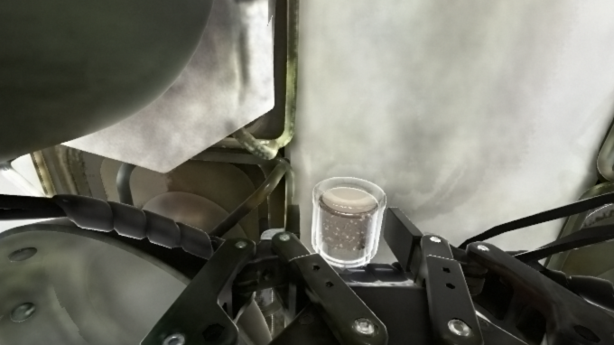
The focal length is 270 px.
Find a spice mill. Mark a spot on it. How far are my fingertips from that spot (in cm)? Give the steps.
Where the fingertips would meet: at (341, 219), depth ≈ 17.2 cm
Spice mill: at (334, 237), depth ≈ 14.9 cm
Ahead = object depth - fingertip depth = 14.9 - 17.2 = -2.3 cm
Right of the fingertips ≈ -0.6 cm
Down from the fingertips ≈ 0.7 cm
Straight-line distance = √(ahead² + right² + down²) = √((-2.3)² + (-0.6)² + 0.7²) = 2.5 cm
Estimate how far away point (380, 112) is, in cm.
15.9
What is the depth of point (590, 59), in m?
0.131
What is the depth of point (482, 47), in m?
0.138
